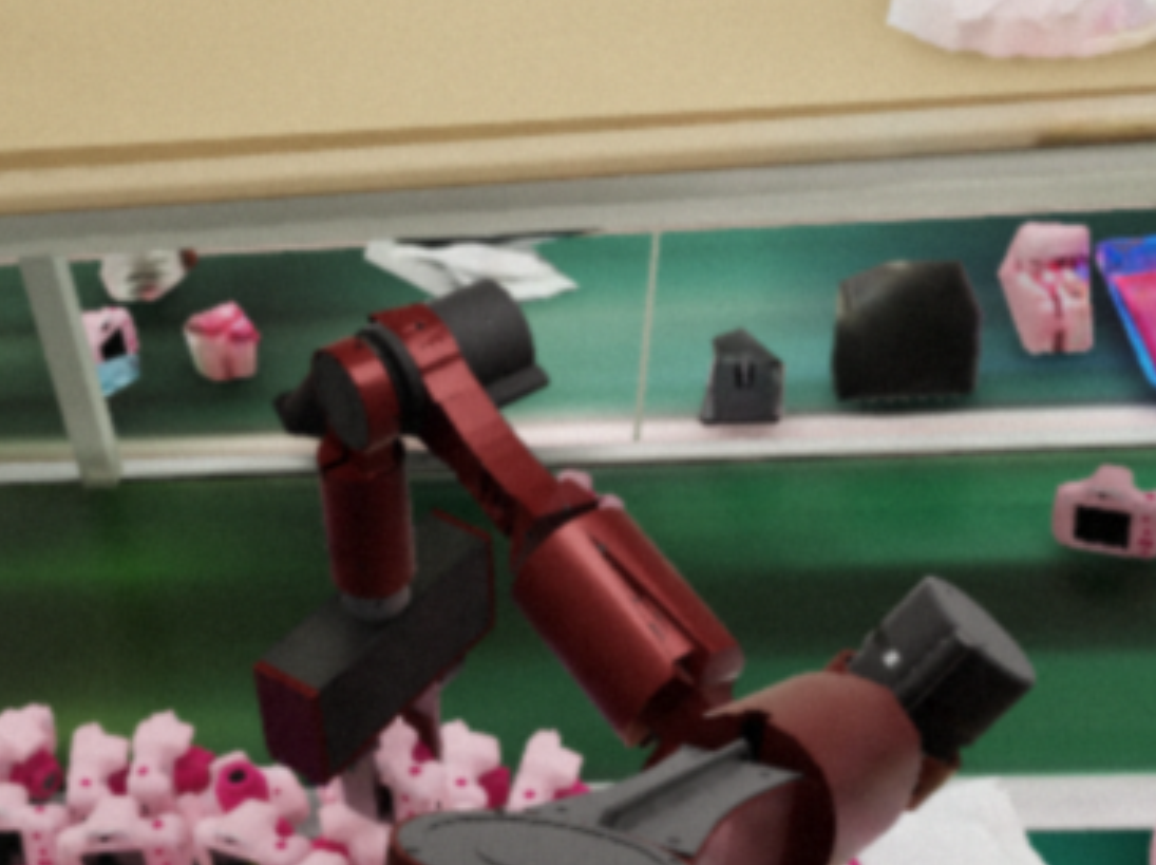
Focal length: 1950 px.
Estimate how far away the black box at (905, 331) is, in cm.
163.6
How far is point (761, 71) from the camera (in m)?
1.107
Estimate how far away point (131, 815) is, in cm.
127.6
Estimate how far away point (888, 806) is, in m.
0.733
